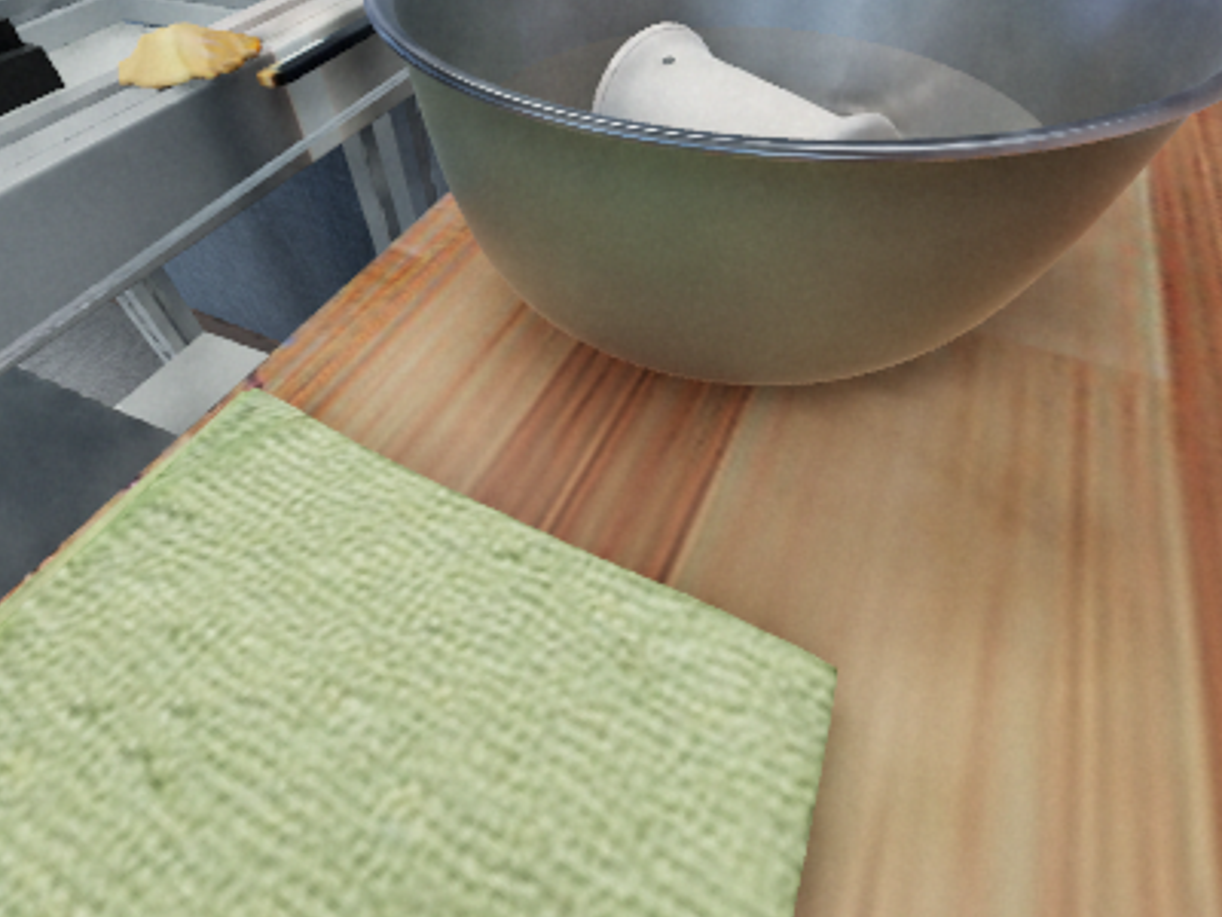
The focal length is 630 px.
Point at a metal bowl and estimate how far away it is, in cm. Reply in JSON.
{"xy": [1131, 29], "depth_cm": 9.7}
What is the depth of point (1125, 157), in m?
0.067
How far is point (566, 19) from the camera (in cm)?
13.8
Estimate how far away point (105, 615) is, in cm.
7.8
